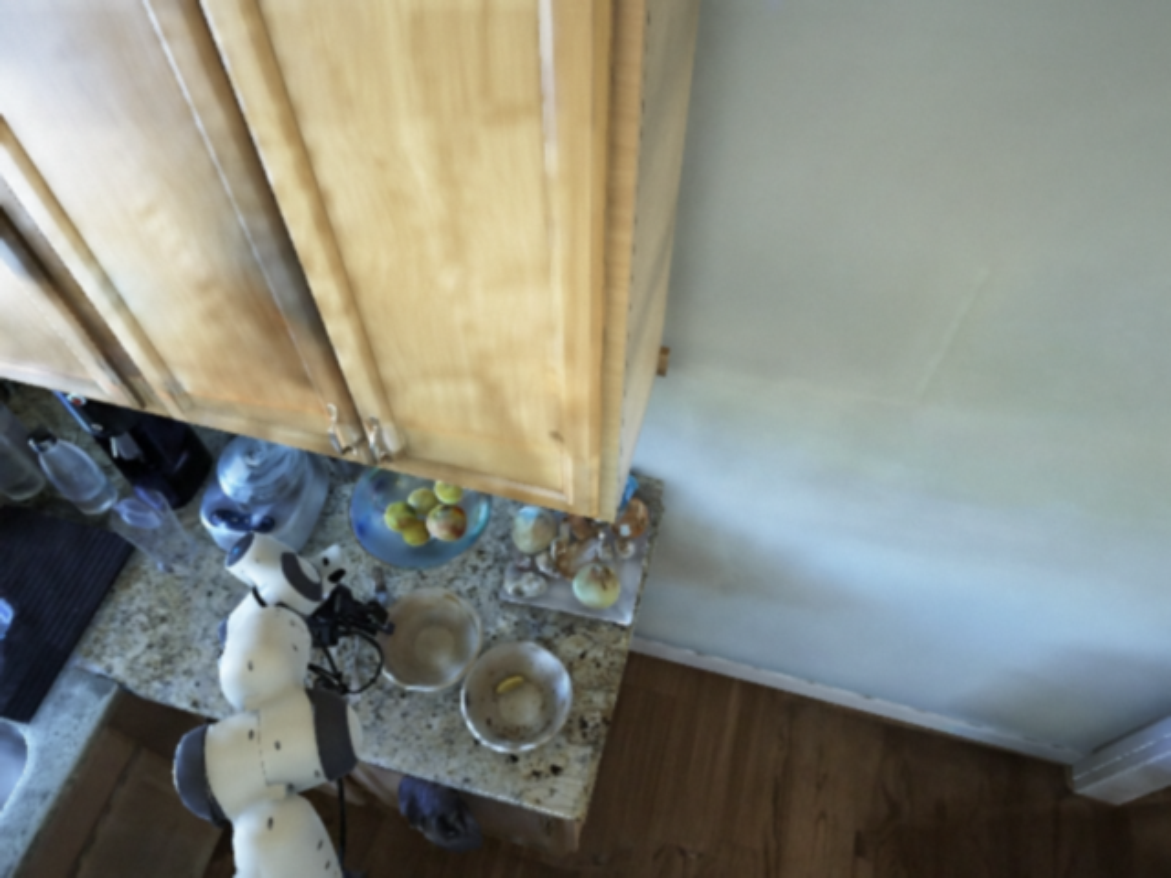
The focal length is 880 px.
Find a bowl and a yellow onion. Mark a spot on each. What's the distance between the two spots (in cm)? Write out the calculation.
Bowl: pixel (427, 653), depth ~ 171.4 cm
Yellow onion: pixel (527, 527), depth ~ 175.6 cm
Gap across the image ~ 31.0 cm
Depth gap = 175.6 - 171.4 = 4.2 cm
Total distance = sqrt(gap across the image**2 + depth gap**2) = sqrt(31.0**2 + 4.2**2) = 31.3 cm
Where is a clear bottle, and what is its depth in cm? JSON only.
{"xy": [55, 465], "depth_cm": 170.0}
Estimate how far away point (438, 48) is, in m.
0.711
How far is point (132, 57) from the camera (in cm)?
80.6
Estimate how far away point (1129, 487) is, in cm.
144.0
